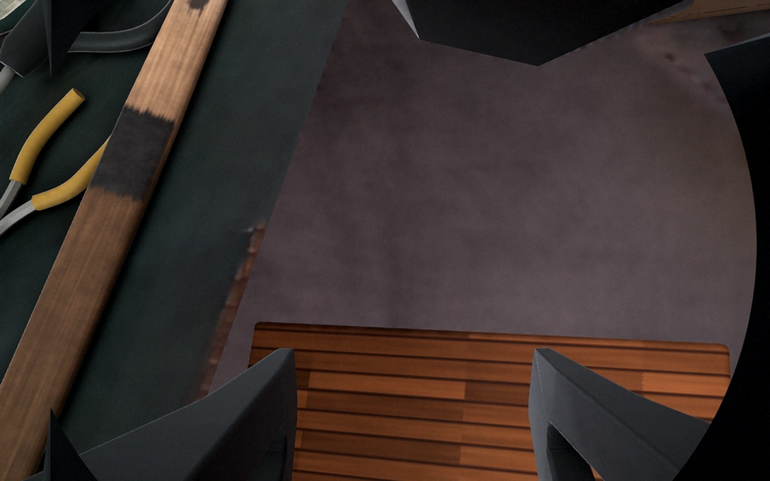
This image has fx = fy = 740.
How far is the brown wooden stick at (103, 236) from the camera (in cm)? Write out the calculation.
True size ≈ 2.7 cm
Opposite edges: (71, 222), (129, 247)
Apparent size = √((129 − 71)² + (247 − 222)²) = 63 px
Depth = focal length × true size / apparent size = 740 × 2.7 / 63 = 31.7 cm
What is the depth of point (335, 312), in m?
1.122
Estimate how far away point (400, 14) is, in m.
1.274
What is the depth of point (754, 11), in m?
1.101
